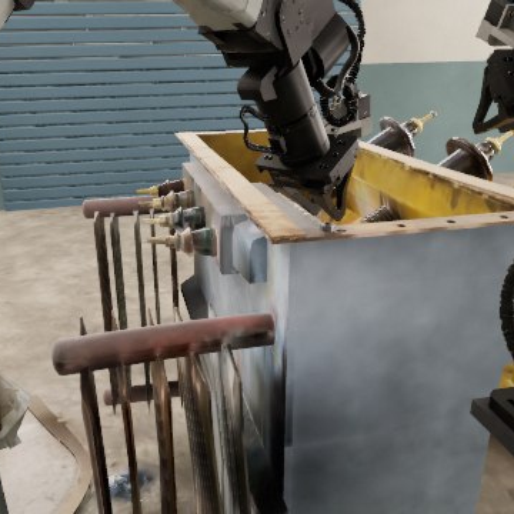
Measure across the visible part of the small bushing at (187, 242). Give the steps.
Real size: about 11.7 cm
Opposite edges: (147, 242), (217, 242)
Size in the image = 217 - 147 = 70 px
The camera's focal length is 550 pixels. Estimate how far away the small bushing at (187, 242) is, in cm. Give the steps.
Distance = focal length * real size / size in the image = 550 * 11.7 / 70 = 91.9 cm
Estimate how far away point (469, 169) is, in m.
1.144
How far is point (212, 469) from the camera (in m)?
0.740
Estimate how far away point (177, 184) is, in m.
1.261
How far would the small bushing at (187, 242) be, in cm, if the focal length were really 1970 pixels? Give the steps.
Distance = focal length * real size / size in the image = 1970 * 11.7 / 70 = 329.3 cm
